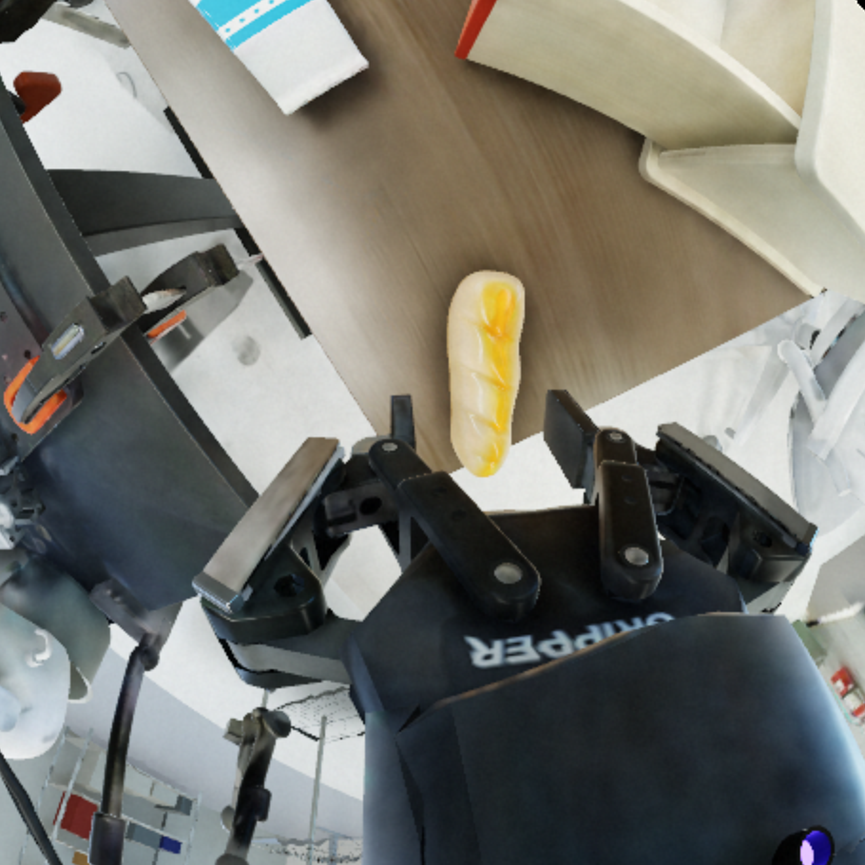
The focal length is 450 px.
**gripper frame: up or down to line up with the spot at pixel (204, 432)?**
down

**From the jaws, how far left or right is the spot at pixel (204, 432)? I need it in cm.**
left: 13.0

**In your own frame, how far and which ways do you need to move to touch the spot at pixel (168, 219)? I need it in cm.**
left: 27.5, up: 8.9, forward: 31.5

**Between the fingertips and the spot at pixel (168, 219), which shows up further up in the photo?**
the spot at pixel (168, 219)

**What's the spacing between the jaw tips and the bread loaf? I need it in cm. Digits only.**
2.6

